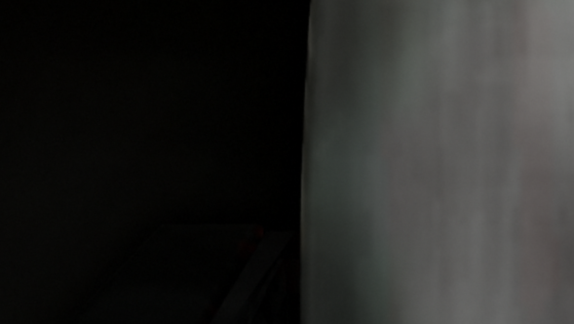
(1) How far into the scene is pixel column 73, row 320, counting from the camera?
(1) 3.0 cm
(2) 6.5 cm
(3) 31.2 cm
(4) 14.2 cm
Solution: 2
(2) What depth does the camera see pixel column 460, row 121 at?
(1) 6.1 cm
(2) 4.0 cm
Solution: 1
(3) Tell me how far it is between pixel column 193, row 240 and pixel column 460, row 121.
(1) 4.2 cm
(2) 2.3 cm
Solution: 2
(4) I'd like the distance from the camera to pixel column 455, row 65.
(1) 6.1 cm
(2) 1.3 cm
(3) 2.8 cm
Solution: 1
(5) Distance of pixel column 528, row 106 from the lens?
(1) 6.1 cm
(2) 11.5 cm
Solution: 1
